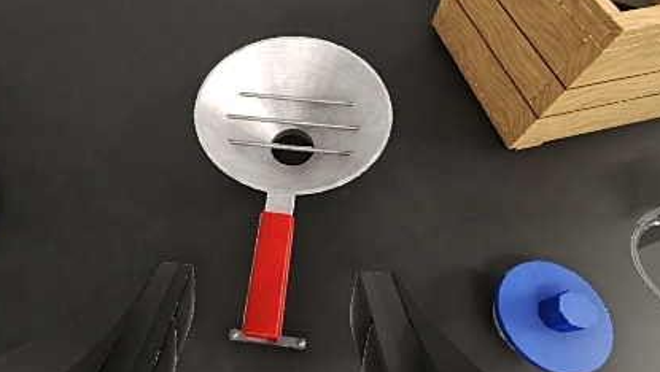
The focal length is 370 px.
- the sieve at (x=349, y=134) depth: 23.4 centimetres
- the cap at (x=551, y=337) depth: 19.8 centimetres
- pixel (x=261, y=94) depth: 23.3 centimetres
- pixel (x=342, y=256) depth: 23.0 centimetres
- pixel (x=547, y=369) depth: 19.2 centimetres
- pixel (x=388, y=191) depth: 25.4 centimetres
